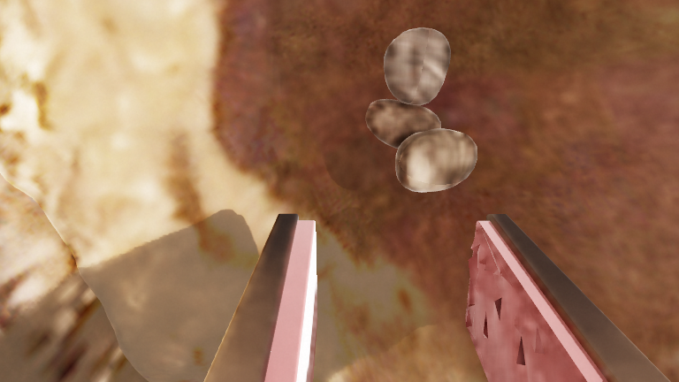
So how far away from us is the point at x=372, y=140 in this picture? around 11.1 centimeters
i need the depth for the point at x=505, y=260 around 6.5 centimeters
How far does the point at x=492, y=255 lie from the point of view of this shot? around 7.0 centimeters
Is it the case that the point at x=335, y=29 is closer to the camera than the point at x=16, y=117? no
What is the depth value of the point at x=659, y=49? around 7.5 centimeters
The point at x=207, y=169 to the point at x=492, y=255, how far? around 5.7 centimeters
